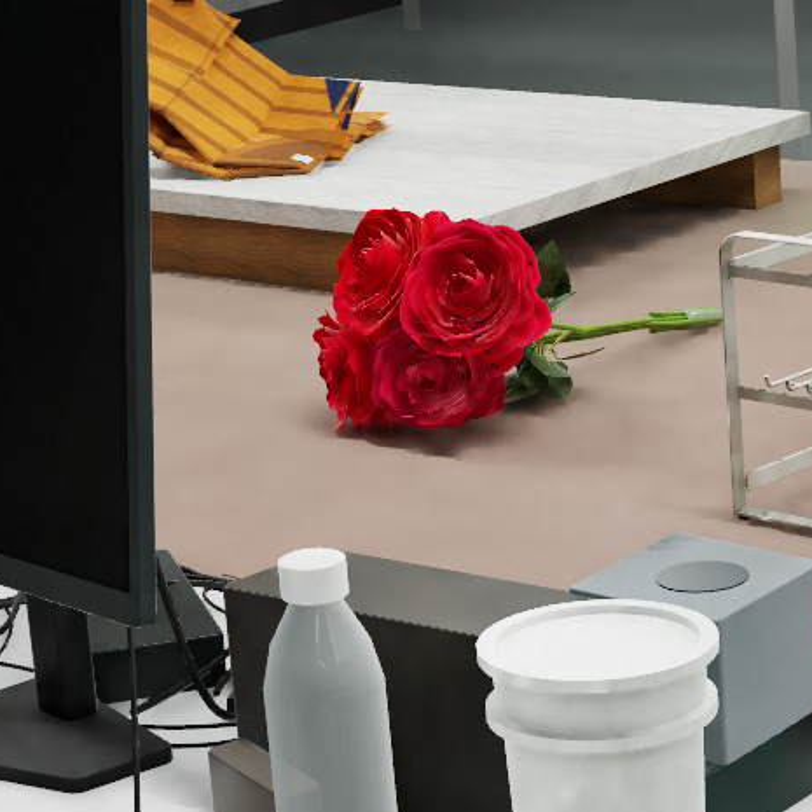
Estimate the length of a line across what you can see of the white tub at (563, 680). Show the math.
True span ≈ 10.2 cm
Edges: (487, 718), (713, 718)
Span in the image = 713 - 487 = 226 px
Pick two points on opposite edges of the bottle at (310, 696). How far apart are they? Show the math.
True span ≈ 5.7 cm
Edges: (263, 701), (385, 690)
Span in the image = sqrt((385 - 263)^2 + (701 - 690)^2) = 122 px
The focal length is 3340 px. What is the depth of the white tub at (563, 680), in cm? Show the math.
Distance = focal length * true span / span in the image = 3340 * 10.2 / 226 = 150.7 cm
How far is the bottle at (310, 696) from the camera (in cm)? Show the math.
Distance = focal length * true span / span in the image = 3340 * 5.7 / 122 = 156.0 cm
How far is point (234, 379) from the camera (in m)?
2.555
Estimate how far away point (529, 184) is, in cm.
277.8
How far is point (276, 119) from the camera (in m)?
2.969
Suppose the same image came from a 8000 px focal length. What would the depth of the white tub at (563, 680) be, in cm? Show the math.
Distance = focal length * true span / span in the image = 8000 * 10.2 / 226 = 361.1 cm
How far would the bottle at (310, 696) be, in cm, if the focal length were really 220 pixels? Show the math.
Distance = focal length * true span / span in the image = 220 * 5.7 / 122 = 10.3 cm
